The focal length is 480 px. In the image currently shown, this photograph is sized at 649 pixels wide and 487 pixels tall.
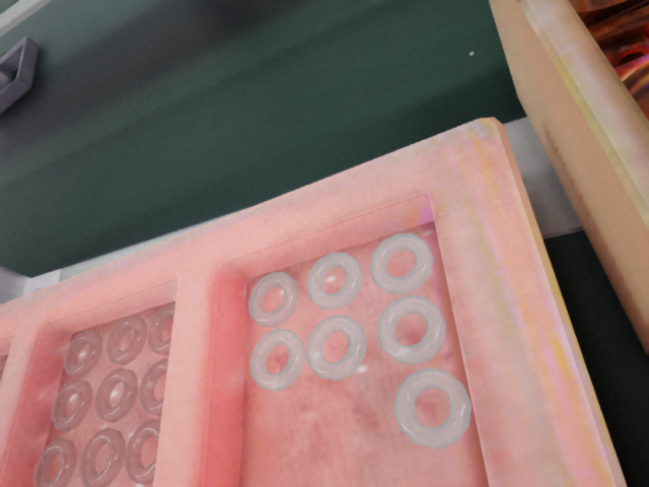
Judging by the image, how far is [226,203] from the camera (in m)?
0.226

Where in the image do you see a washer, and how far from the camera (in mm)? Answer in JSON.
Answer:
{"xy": [316, 360], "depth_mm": 122}

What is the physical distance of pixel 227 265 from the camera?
0.471ft

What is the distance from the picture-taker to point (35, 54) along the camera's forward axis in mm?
479

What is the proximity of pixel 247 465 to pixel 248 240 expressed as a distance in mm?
61

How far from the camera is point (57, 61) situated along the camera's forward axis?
44.4cm

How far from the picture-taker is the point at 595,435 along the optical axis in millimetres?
79

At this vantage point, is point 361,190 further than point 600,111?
Yes

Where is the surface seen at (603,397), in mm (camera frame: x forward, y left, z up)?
(113, -66, -36)

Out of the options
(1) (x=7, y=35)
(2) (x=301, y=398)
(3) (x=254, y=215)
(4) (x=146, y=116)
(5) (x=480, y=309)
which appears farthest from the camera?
(1) (x=7, y=35)

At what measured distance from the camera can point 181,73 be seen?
310 mm

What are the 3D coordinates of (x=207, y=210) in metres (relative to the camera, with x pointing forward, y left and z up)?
(0.231, 0.057, 0.016)

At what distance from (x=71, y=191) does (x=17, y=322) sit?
0.151 metres

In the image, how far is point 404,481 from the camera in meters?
0.103

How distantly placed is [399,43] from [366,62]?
0.66 inches

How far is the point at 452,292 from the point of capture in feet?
0.335

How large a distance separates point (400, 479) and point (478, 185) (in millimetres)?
68

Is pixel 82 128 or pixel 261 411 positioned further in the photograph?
pixel 82 128
